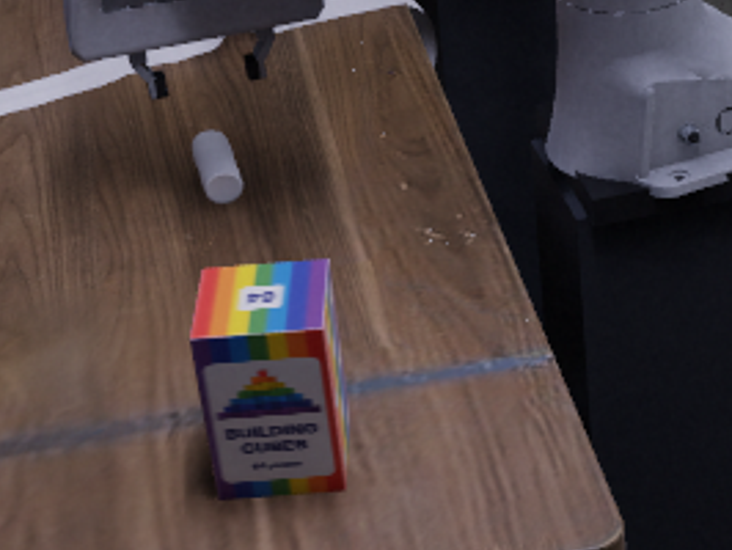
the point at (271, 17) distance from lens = 5.4 feet
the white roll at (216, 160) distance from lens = 5.6 feet
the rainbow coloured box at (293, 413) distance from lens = 4.3 feet
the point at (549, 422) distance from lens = 4.6 feet
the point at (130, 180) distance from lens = 5.7 feet
